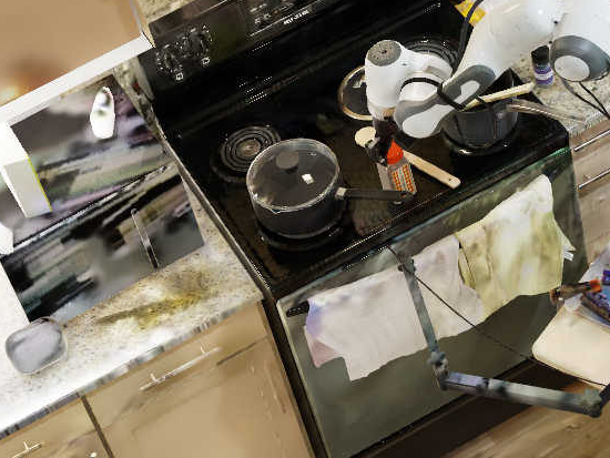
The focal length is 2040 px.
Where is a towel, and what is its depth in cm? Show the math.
Pixel: (507, 263)
Edges: (461, 269), (558, 227)
Apparent span = √((558 − 461)² + (269 − 227)²) = 106 px
Actual span ≈ 24.7 cm
Depth = focal length × actual span ÷ apparent span = 2040 × 24.7 ÷ 106 = 475.4 cm
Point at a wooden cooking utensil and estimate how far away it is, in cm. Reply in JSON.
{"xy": [439, 174], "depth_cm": 451.4}
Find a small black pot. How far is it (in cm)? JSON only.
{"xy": [274, 222], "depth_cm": 445.0}
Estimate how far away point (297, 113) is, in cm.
474.3
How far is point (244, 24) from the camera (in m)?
4.66
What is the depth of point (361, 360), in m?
4.59
